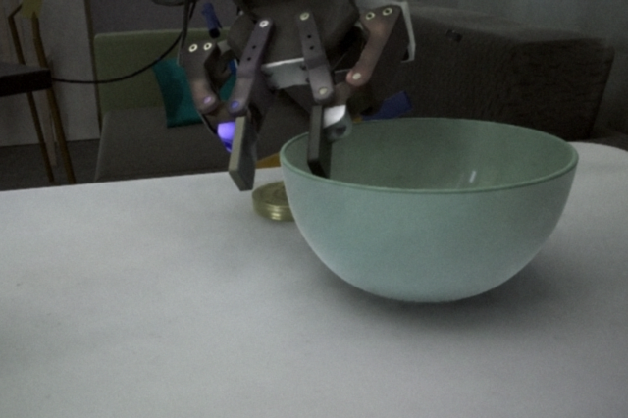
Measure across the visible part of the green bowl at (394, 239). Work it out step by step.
Actual size ≈ 12.7 cm
Edge pixels: (291, 210), (562, 210)
Size in pixels = 562 − 291 = 271 px
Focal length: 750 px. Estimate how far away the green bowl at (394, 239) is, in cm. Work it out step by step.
Depth = focal length × actual size / size in pixels = 750 × 12.7 / 271 = 35.1 cm
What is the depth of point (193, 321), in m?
0.38
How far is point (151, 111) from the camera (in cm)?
210.6
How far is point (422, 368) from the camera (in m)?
0.33
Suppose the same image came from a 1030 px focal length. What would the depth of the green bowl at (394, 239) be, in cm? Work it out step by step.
Depth = focal length × actual size / size in pixels = 1030 × 12.7 / 271 = 48.3 cm
